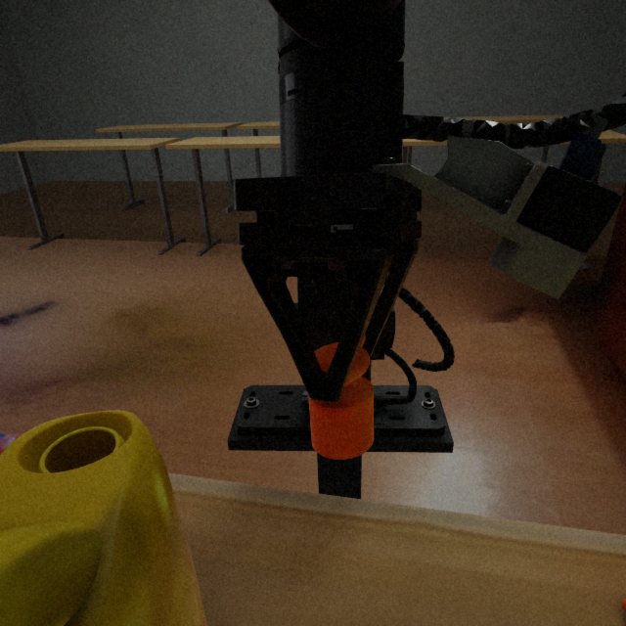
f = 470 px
> The spot at [590, 144] is how far from the camera? Use centimetres.
18 cm
> From this vantage point, how far off is the spot at [53, 613]? Use centimetres.
10 cm
> Judge whether the spot at [162, 347] lies more than 400 cm away from the camera.
no
> How much farther from the camera is the spot at [617, 474] than the spot at [304, 29]? Use centimetres.
114 cm
> i need the depth for the spot at [270, 322]
Use centimetres.
222 cm
> I want to know how far the spot at [157, 342] is from the camera. Use centimetres.
208 cm
> I'd like to know the distance between the spot at [162, 347] and the spot at [590, 144]. Use centimetres.
202 cm
